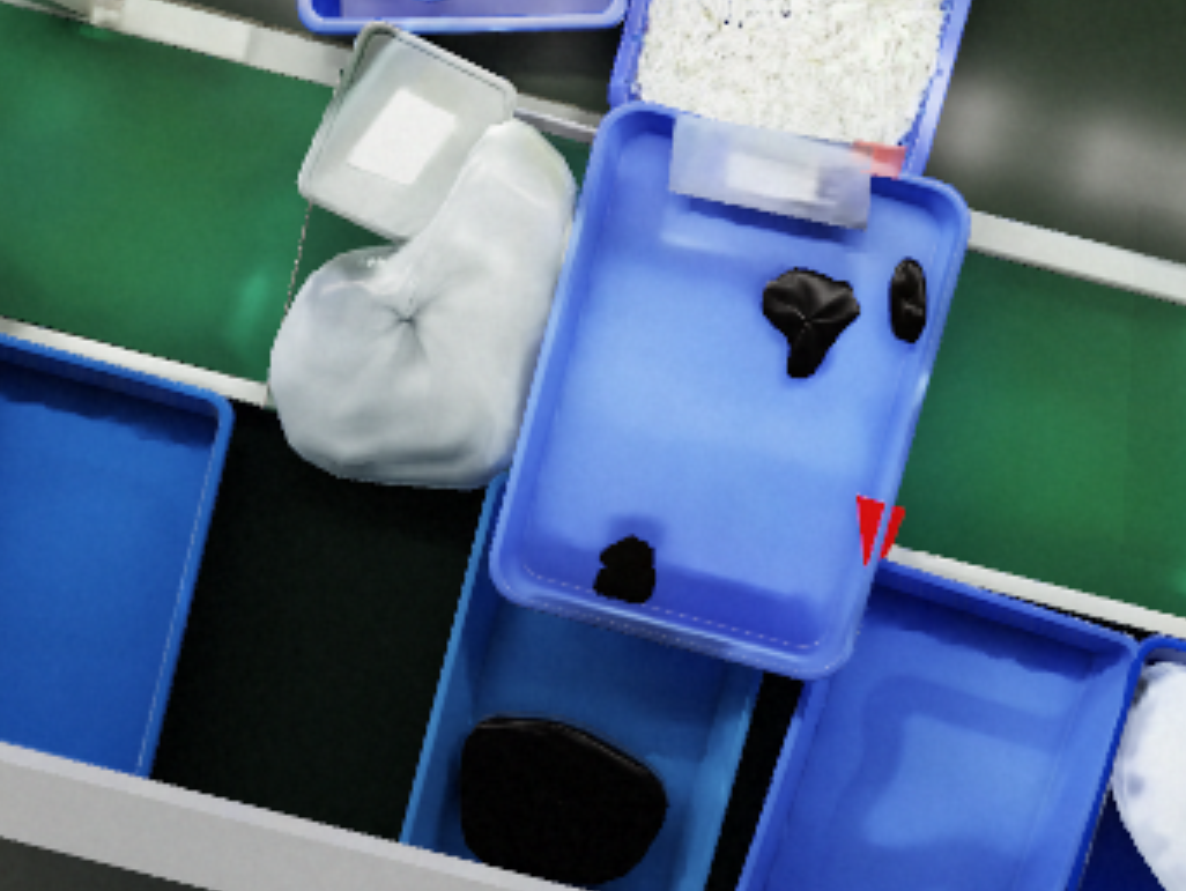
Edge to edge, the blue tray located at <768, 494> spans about 0.35 m.
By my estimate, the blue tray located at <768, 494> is 1.58 m from the camera.
